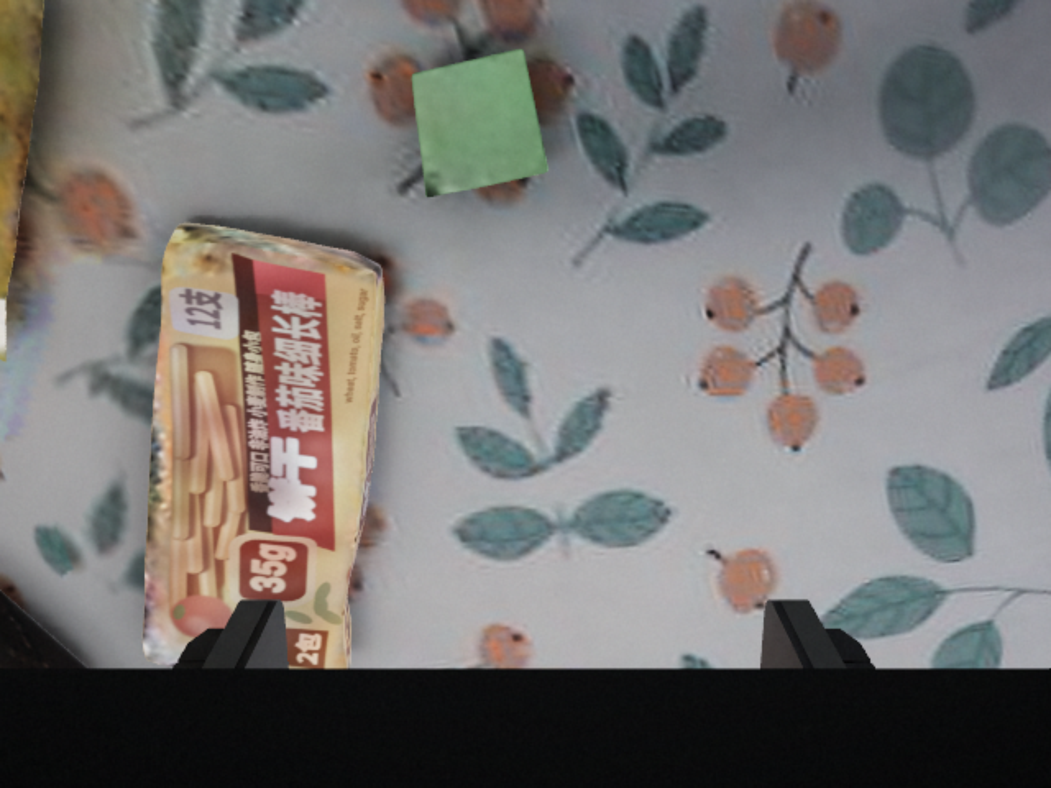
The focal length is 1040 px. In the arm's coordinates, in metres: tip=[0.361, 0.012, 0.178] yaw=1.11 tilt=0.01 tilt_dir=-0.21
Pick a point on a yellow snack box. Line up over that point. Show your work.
Yellow snack box: at (215, 534)
Spot straight below the gripper: (523, 366)
Offset right in the image: about -0.106 m
Offset up in the image: about -0.054 m
Image right, in the arm's axes = (cos(yaw), sin(yaw)) = (cos(1.11), sin(1.11)) = (0.445, 0.896)
Image up, in the arm's axes = (-sin(yaw), cos(yaw)) = (-0.896, 0.445)
Move = offset right * image right + offset up * image up = -0.106 * (0.445, 0.896) + (-0.054) * (-0.896, 0.445) = (0.001, -0.119) m
Target = tip + move = (0.361, 0.012) + (0.001, -0.119) = (0.362, -0.107) m
Distance to move = sqrt(0.001^2 + (-0.119)^2) = 0.119 m
Already lined up (within 0.02 m)? 0.119 >= 0.02, so no
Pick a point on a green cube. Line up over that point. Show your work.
Green cube: at (493, 105)
Spot straight below the gripper: (523, 366)
Offset right in the image: about -0.010 m
Offset up in the image: about 0.089 m
Image right, in the arm's axes = (cos(yaw), sin(yaw)) = (cos(1.11), sin(1.11)) = (0.445, 0.896)
Image up, in the arm's axes = (-sin(yaw), cos(yaw)) = (-0.896, 0.445)
Move = offset right * image right + offset up * image up = -0.010 * (0.445, 0.896) + 0.089 * (-0.896, 0.445) = (-0.084, 0.031) m
Target = tip + move = (0.361, 0.012) + (-0.084, 0.031) = (0.277, 0.043) m
Distance to move = sqrt((-0.084)^2 + 0.031^2) = 0.090 m
Already lined up (within 0.02 m)? 0.090 >= 0.02, so no
